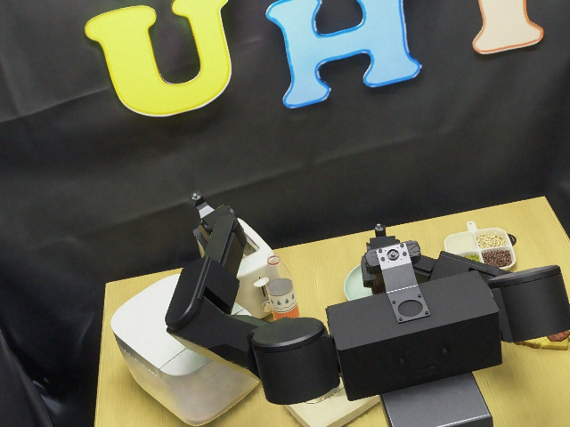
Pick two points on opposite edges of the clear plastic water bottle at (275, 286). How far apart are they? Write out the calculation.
Real size ≈ 6.2 cm
Endpoints: (266, 288), (293, 283)
Apparent size = √((293 - 266)² + (288 - 283)²) = 27 px
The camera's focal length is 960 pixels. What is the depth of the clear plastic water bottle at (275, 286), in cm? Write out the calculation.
Distance = focal length × real size / apparent size = 960 × 6.2 / 27 = 220.4 cm
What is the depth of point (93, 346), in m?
2.685
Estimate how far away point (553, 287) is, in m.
1.533
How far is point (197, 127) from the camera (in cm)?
241.3
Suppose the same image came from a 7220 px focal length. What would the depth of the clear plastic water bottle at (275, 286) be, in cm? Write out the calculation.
Distance = focal length × real size / apparent size = 7220 × 6.2 / 27 = 1657.9 cm
